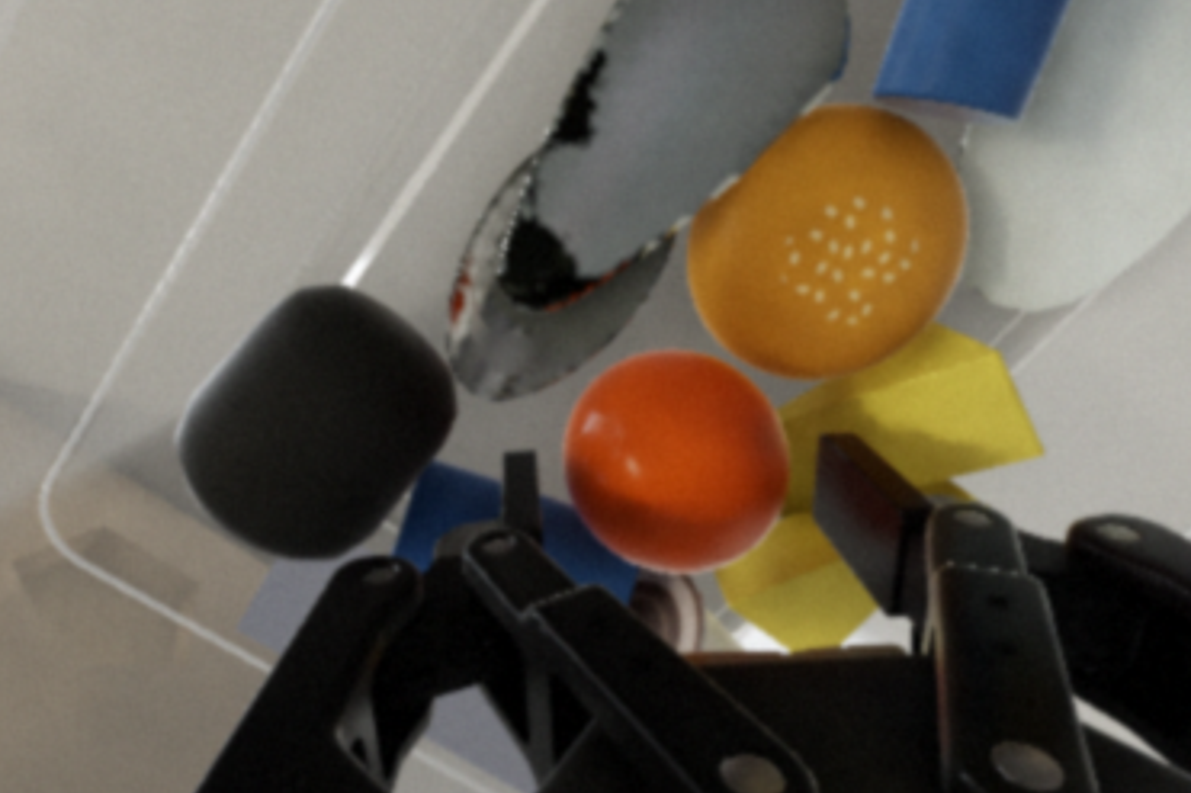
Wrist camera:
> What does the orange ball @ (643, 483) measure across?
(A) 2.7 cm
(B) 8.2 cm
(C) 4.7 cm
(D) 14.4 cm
C
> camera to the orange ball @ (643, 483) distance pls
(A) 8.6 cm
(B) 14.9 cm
B
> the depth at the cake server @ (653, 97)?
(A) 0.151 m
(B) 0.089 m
A
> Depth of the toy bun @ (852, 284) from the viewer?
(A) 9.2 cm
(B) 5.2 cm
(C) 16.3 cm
C
